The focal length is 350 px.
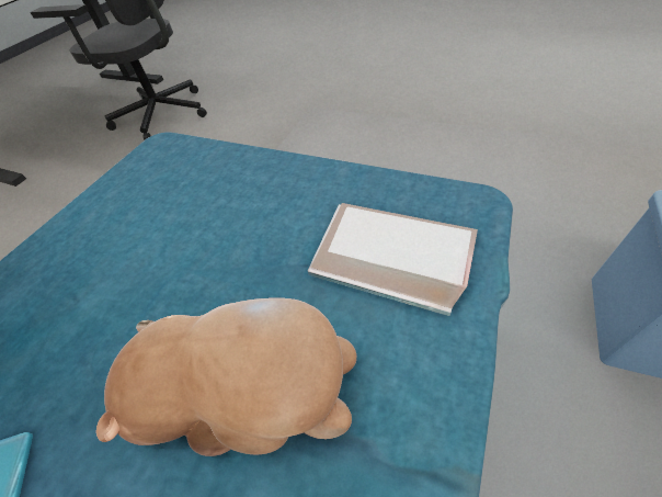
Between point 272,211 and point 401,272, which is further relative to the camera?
point 272,211

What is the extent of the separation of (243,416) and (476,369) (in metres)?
0.24

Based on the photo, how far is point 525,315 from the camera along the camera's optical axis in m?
1.16

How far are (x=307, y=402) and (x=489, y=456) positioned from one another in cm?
88.8

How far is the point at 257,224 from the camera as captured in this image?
53.8cm

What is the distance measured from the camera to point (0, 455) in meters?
0.35

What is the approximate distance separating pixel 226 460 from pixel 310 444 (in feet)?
0.27

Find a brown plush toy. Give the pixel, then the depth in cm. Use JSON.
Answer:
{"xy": [267, 381], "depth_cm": 27.2}

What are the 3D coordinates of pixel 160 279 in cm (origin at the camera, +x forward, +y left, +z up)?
(48.9, 23.7, -4.3)

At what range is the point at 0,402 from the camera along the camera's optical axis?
0.40m

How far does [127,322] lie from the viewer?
449 millimetres

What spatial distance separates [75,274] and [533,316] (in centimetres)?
123.5

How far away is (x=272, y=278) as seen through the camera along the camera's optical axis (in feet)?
1.54

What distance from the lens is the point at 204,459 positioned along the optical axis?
0.34 metres

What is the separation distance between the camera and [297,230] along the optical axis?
1.706 feet

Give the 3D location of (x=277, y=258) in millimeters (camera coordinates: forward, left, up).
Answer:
(490, 74, -14)

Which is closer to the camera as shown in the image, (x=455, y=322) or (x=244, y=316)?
(x=244, y=316)

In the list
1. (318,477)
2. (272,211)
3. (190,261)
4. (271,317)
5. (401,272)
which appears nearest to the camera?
(271,317)
